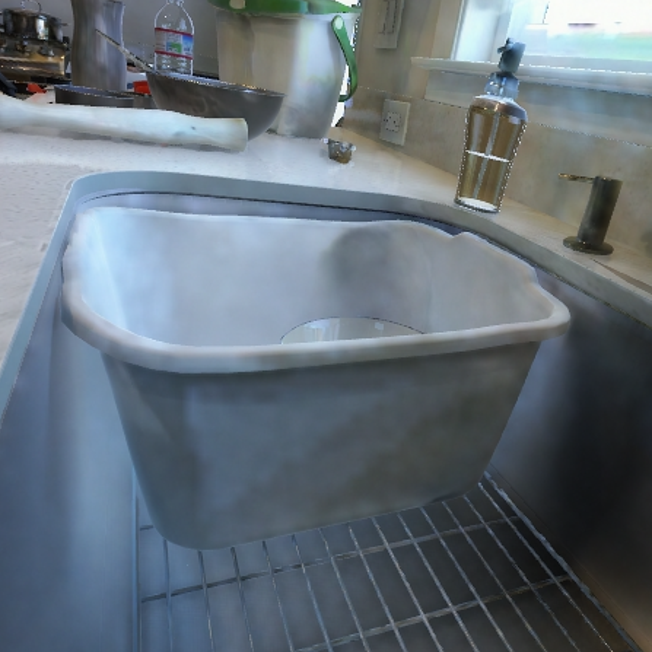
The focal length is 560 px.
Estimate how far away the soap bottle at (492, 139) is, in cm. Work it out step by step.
True size: about 18.3 cm
Opposite edges: (482, 212), (508, 38)
Size in the image = sqrt((508 - 482)^2 + (212 - 38)^2) = 176 px
Distance = focal length * true size / size in the image = 560 * 18.3 / 176 = 58.2 cm
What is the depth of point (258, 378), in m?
0.34
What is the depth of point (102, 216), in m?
0.50
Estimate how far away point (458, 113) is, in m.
0.92
